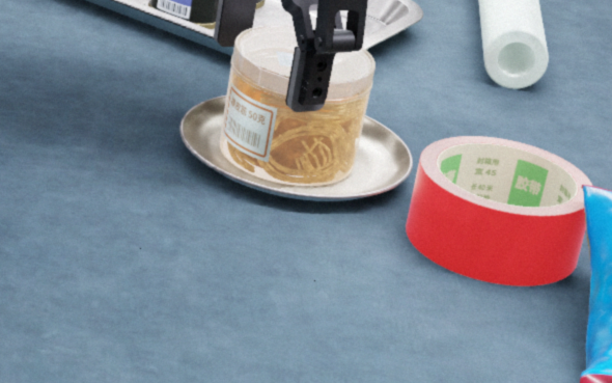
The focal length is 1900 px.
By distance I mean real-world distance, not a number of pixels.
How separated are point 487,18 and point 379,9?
0.087 metres

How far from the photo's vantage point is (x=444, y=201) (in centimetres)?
104.5

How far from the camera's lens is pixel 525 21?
130.9 cm

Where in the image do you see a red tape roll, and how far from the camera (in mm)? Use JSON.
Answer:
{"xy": [512, 198], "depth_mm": 1122}

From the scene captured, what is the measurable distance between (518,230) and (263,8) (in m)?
0.391

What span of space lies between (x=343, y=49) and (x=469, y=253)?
0.432 feet

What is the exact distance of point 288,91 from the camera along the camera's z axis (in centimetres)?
106.9

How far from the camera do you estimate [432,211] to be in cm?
105.4

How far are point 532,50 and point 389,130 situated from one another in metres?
0.165

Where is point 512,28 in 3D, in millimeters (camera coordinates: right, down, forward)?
(141, -111, 1295)

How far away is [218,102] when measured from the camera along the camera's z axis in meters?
1.183

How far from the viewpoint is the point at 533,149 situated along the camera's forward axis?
3.648ft

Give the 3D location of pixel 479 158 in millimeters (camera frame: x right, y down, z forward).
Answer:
(102, -19, 1112)

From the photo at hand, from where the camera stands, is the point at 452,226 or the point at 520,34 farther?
the point at 520,34

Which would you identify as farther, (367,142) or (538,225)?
(367,142)

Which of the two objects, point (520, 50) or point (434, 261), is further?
point (520, 50)

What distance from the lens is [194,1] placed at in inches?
50.98

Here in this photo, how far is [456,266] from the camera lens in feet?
3.448
